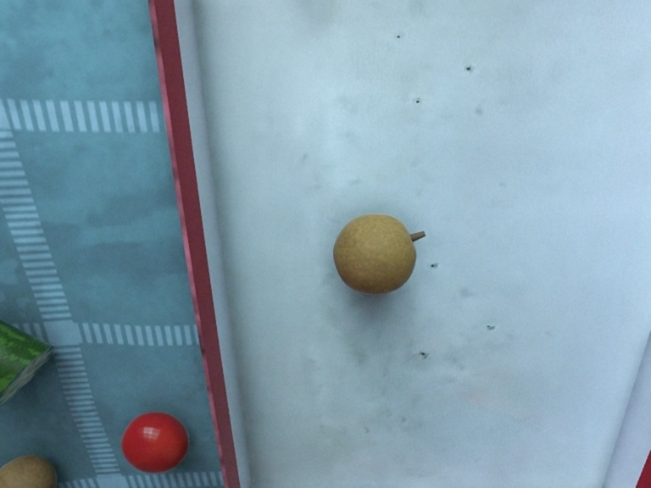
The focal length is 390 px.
<question>How long would a straight line from the yellowish brown fruit at 370,269 to the red cherry tomato at 167,440 be? Round it.</question>
<answer>0.12 m.</answer>
<question>How far does the red cherry tomato at 167,440 lie from the point of view of this shot? Round it.</question>
<answer>0.17 m.</answer>
<question>Which one is farther, camera-wise: the point at 269,449 or the point at 202,207?</question>
<answer>The point at 269,449.</answer>
<question>dist the point at 269,449 to the point at 535,29? Round it.</question>
<answer>0.21 m.</answer>
<question>Tell me how far into the scene the point at 535,29 sits, measured from the camera. Round it.</question>
<answer>0.13 m.</answer>
<question>Give the 3D distance separating the point at 557,374 and the point at 627,216. Round it.</question>
<answer>0.08 m.</answer>
<question>What is the direct line distance between the point at 553,7 and the point at 614,150? Round it.</question>
<answer>0.05 m.</answer>
